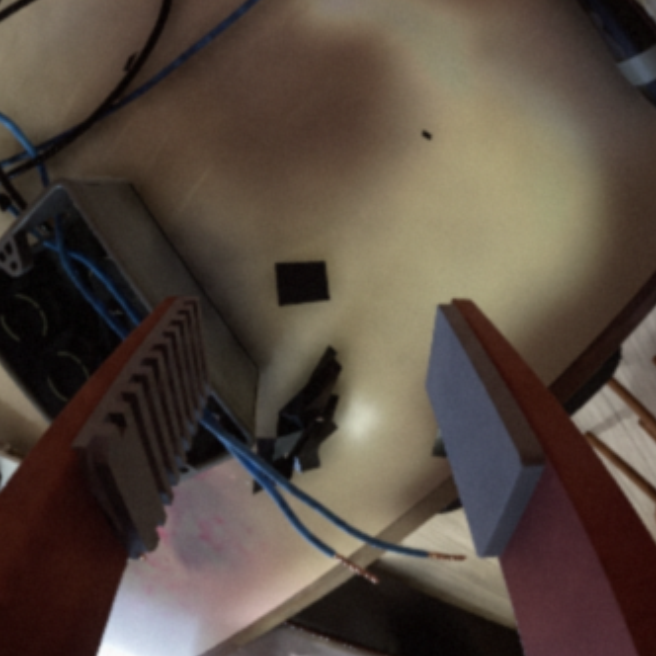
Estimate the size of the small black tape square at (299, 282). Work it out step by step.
Physical size ≈ 1.9 cm
Edge pixels: (276, 284), (327, 280)
Size in pixels = √((327 - 276)² + (284 - 280)²) = 51 px
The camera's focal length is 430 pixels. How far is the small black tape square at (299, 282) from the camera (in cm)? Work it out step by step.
Distance = focal length × physical size / size in pixels = 430 × 1.9 / 51 = 16.0 cm
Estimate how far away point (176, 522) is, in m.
0.224
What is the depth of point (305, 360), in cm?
17.6
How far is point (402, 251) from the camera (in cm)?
15.4
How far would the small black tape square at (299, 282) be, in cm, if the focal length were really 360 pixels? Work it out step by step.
Distance = focal length × physical size / size in pixels = 360 × 1.9 / 51 = 13.4 cm
